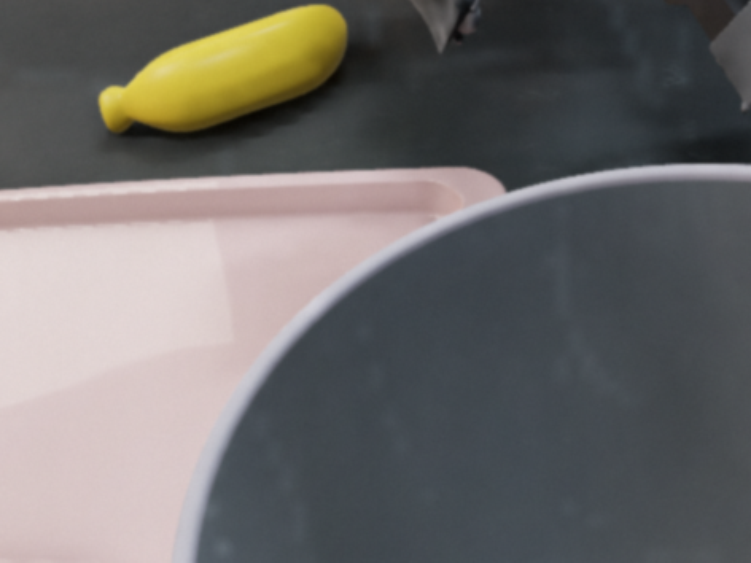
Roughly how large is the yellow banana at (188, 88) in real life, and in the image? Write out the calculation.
Real span ≈ 9.3 cm
Edge pixels: (103, 117), (346, 35)
Span in the image = √((346 − 103)² + (117 − 35)²) = 256 px
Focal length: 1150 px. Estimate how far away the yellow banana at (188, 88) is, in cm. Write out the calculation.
Depth = focal length × real span ÷ span in the image = 1150 × 9.3 ÷ 256 = 41.8 cm
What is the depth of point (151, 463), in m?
0.289
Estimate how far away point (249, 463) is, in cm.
15.3
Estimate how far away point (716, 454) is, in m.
0.201
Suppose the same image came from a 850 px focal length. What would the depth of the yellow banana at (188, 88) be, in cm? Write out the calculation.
Depth = focal length × real span ÷ span in the image = 850 × 9.3 ÷ 256 = 30.9 cm
